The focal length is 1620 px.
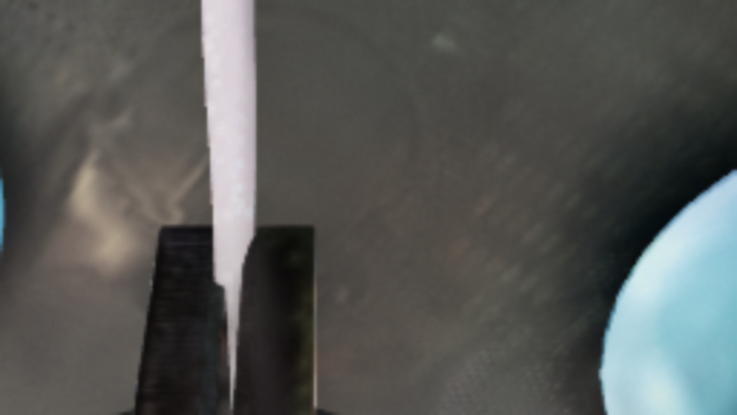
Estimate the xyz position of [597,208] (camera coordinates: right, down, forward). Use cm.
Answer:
(4.1, 0.0, 29.2)

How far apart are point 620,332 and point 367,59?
0.225ft

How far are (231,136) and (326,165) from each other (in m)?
0.15

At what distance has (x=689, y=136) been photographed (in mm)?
284

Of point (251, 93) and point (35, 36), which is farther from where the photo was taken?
point (35, 36)

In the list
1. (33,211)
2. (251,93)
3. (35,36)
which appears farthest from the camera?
(33,211)

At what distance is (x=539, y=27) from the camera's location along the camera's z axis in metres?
0.27

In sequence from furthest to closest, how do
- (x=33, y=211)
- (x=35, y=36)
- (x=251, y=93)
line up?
(x=33, y=211) → (x=35, y=36) → (x=251, y=93)

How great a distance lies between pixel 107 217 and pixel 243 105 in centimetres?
15.5

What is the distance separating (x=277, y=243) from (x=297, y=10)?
122 mm

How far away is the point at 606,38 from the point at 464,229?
4.5 centimetres

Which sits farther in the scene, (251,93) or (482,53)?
(482,53)

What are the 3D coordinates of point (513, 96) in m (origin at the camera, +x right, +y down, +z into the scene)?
(0.025, -0.019, 0.278)

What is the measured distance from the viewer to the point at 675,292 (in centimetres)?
28.9

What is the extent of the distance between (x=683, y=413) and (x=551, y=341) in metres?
0.03

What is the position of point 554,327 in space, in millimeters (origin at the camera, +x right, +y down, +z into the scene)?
(35, 23, 308)

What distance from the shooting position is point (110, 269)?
0.29 metres

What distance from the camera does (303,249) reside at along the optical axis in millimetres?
149

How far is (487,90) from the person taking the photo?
0.28 m

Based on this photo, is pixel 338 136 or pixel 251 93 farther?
pixel 338 136

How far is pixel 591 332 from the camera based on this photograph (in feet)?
1.01

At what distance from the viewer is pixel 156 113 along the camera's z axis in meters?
0.28

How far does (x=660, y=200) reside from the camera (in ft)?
0.96
